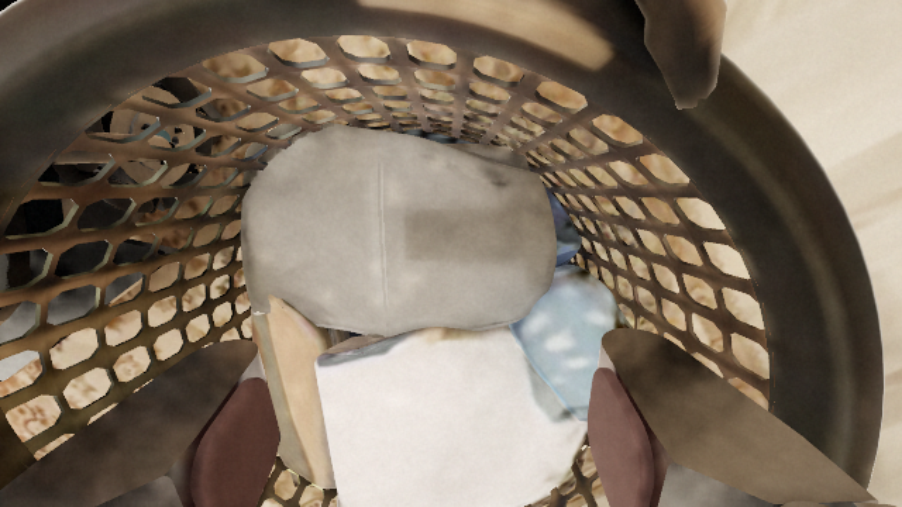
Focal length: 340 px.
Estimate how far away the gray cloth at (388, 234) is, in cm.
28.2
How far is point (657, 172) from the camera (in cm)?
41.0
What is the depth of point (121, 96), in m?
0.137
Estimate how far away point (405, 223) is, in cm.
26.7
